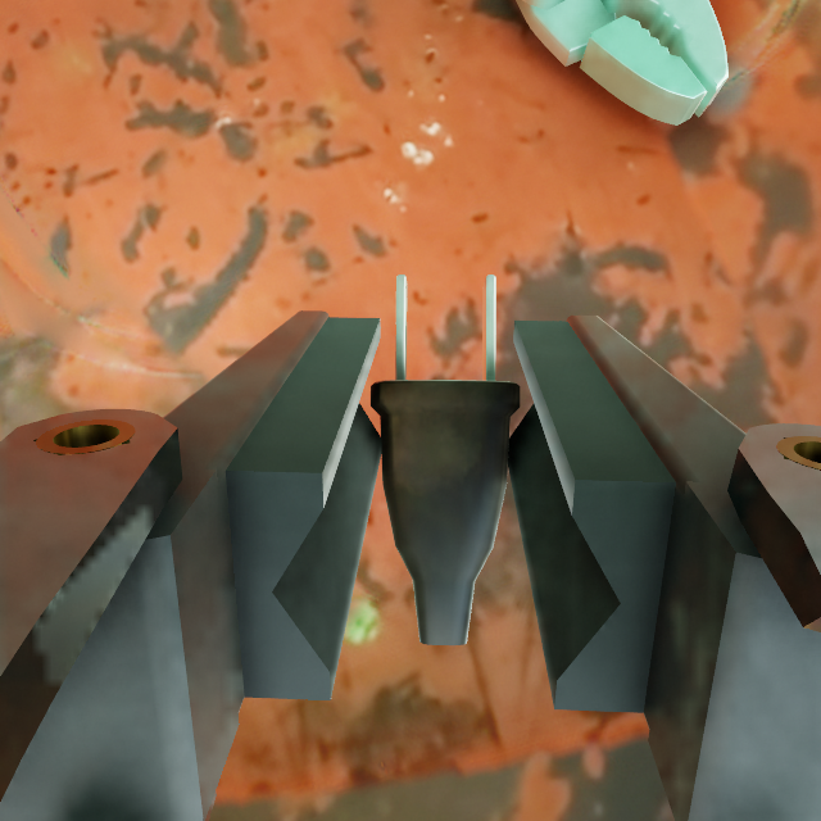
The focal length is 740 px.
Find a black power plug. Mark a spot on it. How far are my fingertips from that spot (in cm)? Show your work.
Where the fingertips would meet: pixel (445, 394), depth: about 10.9 cm
Black power plug: pixel (429, 470), depth: about 10.5 cm
Forward = object depth - fingertip depth = 10.5 - 10.9 = -0.4 cm
Right of the fingertips: about -0.2 cm
Down from the fingertips: about 1.1 cm
Straight-line distance = sqrt(forward^2 + right^2 + down^2) = sqrt((-0.4)^2 + (-0.2)^2 + 1.1^2) = 1.2 cm
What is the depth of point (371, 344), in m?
0.094
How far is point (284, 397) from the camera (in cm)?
7.4
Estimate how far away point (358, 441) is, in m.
0.102
